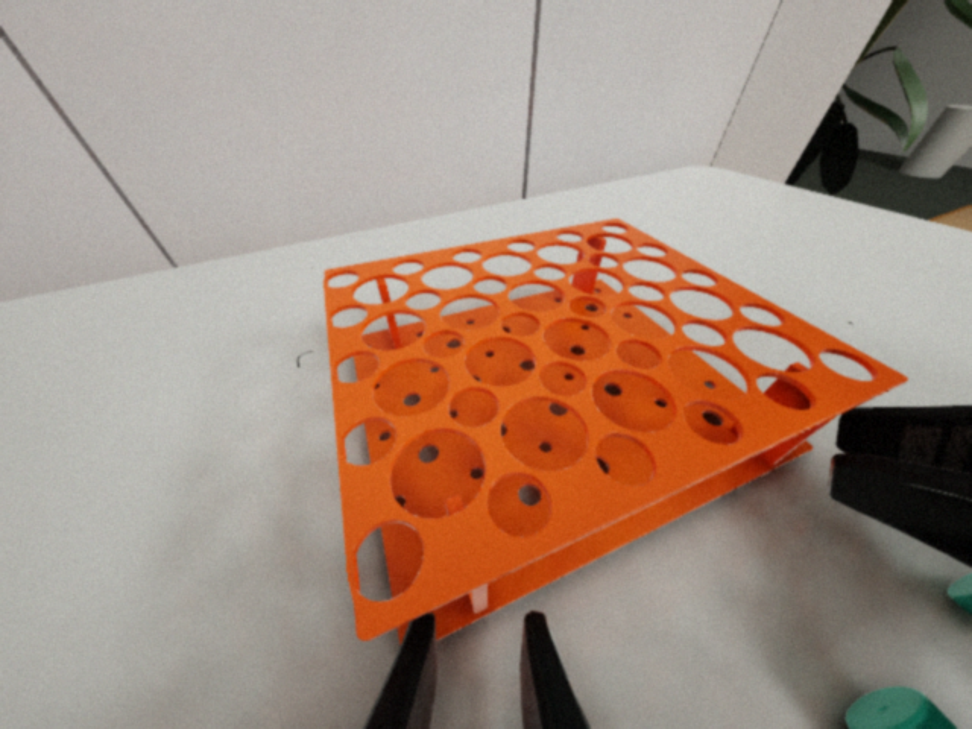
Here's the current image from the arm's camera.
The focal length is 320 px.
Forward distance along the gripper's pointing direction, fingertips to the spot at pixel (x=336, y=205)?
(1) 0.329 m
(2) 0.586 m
(1)
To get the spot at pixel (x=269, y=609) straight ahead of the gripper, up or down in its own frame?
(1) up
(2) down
(2)
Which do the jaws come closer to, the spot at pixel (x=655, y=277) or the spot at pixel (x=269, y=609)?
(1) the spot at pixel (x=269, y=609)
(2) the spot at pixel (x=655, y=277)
(1)
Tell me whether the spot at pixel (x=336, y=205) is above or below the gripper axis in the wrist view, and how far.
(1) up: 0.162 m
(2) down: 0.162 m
(1)
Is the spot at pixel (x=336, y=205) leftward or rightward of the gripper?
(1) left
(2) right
(1)
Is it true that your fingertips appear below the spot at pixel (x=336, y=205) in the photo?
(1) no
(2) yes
(2)
